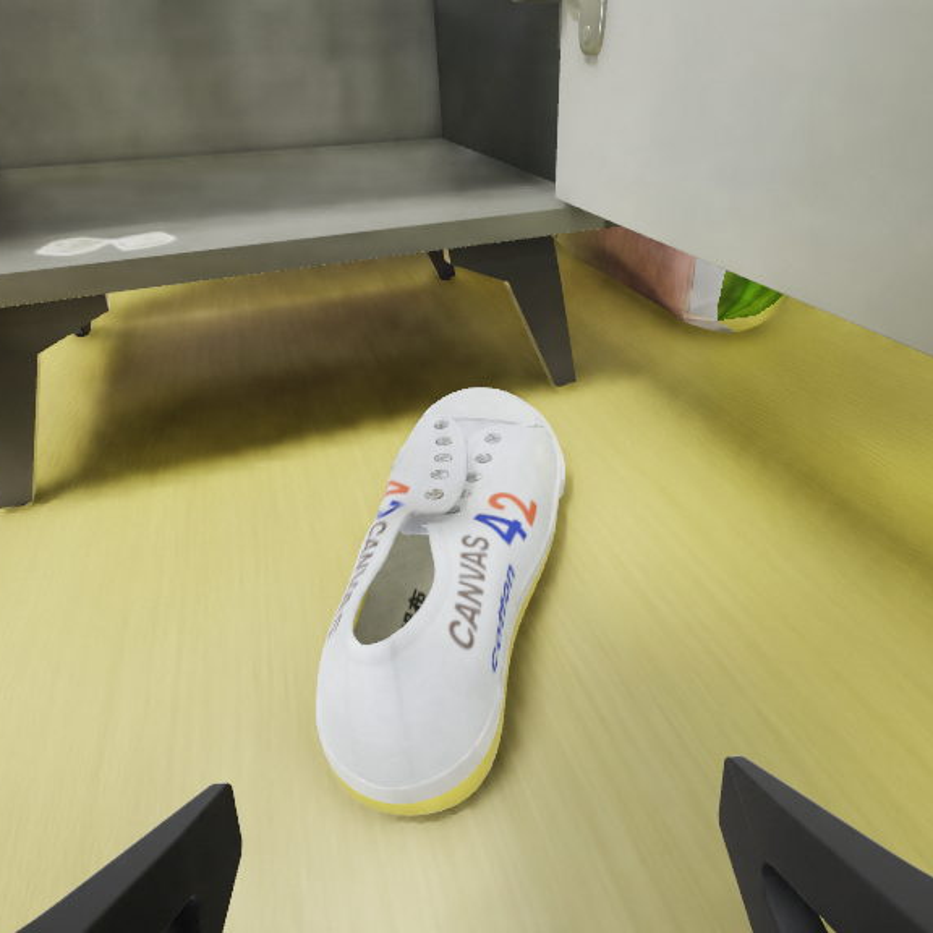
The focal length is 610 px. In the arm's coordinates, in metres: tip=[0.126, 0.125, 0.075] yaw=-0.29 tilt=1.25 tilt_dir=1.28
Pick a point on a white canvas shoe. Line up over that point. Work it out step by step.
White canvas shoe: pixel (439, 532)
Where the gripper would land: below the picture
Gap right in the picture ≈ -0.015 m
Gap up in the picture ≈ 0.144 m
Picture right, in the arm's axes = (cos(yaw), sin(yaw)) = (cos(-0.29), sin(-0.29)) = (0.958, -0.286)
Picture up, in the arm's axes = (-sin(yaw), cos(yaw)) = (0.286, 0.958)
Move = gap right × picture right + gap up × picture up = -0.015 × (0.958, -0.286) + 0.144 × (0.286, 0.958) = (0.027, 0.142) m
New position = tip + move = (0.126, 0.125) + (0.027, 0.142) = (0.153, 0.267) m
Length of the move = √(0.027² + 0.142²) = 0.145 m
Lined up already (within 0.02 m)? 0.145 ≥ 0.02, so no
